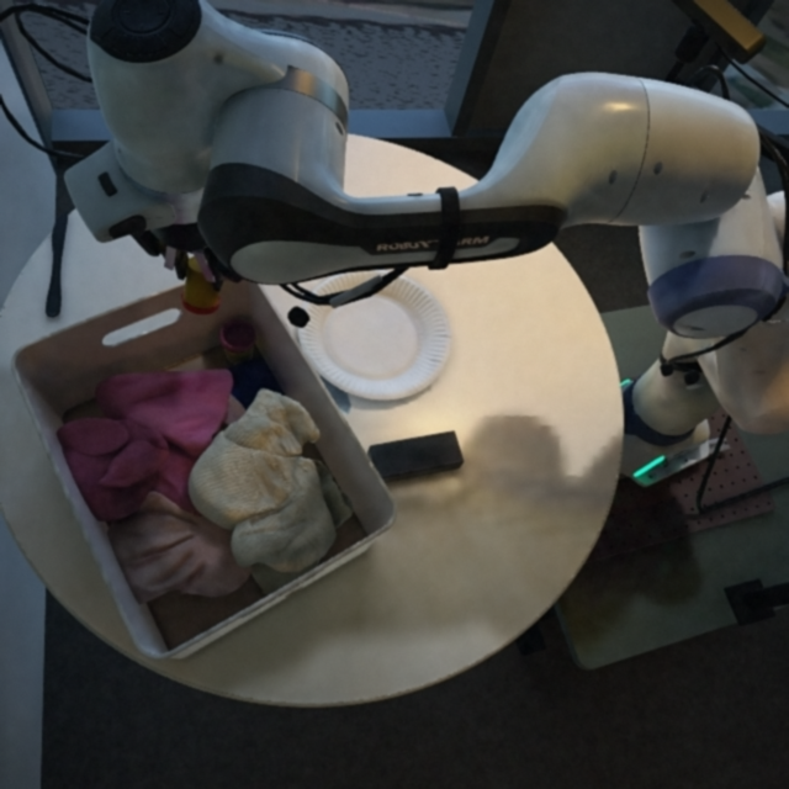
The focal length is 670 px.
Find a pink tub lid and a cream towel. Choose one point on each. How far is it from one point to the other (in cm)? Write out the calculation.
Pink tub lid: pixel (232, 331), depth ≈ 90.7 cm
Cream towel: pixel (277, 502), depth ≈ 76.9 cm
Gap across the image ≈ 22.8 cm
Depth gap = 90.7 - 76.9 = 13.8 cm
Total distance = sqrt(gap across the image^2 + depth gap^2) = sqrt(22.8^2 + 13.8^2) = 26.7 cm
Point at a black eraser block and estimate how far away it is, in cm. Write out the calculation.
Location: (428, 451)
Opposite edges: (411, 437), (419, 475)
Span in the image = sqrt((419 - 411)^2 + (475 - 437)^2) = 39 px
Real span ≈ 5.3 cm
Depth = focal length * real span / span in the image = 670 * 5.3 / 39 = 91.1 cm
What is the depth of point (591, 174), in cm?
47.7
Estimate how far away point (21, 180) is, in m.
1.917
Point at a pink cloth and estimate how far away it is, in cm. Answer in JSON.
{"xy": [141, 443], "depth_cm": 74.5}
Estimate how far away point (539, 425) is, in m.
0.984
